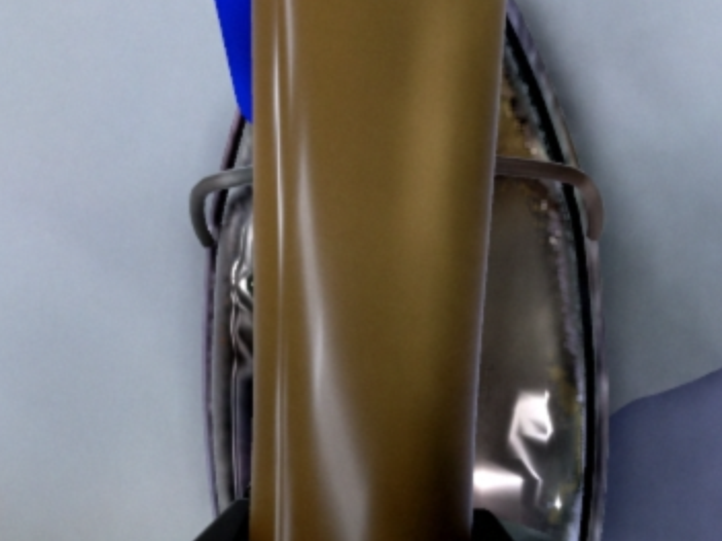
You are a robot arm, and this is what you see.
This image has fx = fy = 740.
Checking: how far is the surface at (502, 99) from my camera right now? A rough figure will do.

Around 16 cm

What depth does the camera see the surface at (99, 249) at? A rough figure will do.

Around 22 cm

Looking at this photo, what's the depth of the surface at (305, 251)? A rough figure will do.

Around 8 cm

